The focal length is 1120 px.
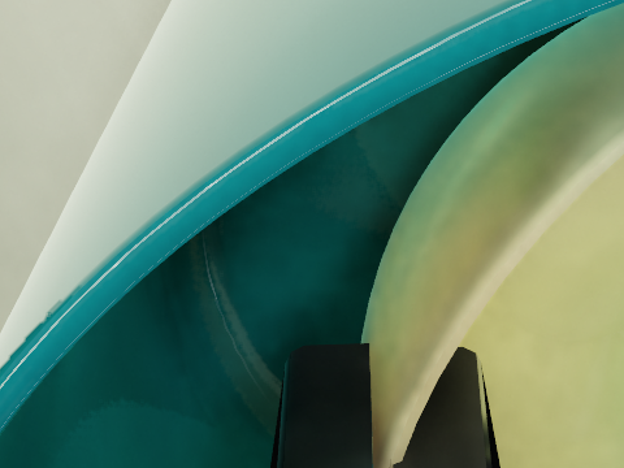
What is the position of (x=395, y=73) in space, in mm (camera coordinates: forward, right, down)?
(40, 3, -6)

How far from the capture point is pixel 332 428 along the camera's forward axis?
78 mm

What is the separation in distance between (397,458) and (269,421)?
7.4cm

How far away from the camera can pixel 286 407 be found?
0.081 m

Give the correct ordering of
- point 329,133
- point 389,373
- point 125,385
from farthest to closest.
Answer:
1. point 125,385
2. point 389,373
3. point 329,133

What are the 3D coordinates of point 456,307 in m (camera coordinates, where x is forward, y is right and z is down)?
(0.071, 0.009, 0.005)

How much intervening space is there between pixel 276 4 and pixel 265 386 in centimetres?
9.4

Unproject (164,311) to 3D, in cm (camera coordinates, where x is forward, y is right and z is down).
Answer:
(13.4, -1.8, 0.9)

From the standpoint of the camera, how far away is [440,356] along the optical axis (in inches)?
2.80

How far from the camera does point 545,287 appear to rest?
118 mm

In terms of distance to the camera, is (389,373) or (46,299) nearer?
(46,299)

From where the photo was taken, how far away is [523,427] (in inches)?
4.81

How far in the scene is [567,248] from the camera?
11.6 cm

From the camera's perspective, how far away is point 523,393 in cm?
12.2

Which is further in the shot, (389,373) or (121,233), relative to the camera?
(389,373)

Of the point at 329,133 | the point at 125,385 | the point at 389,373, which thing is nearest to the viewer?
the point at 329,133

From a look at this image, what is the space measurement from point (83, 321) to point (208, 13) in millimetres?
30

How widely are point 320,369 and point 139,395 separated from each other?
0.044 meters

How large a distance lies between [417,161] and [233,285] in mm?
28

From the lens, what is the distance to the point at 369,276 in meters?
0.139

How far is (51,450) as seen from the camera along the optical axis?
0.304 feet

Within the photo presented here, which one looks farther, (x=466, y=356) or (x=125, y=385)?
(x=125, y=385)
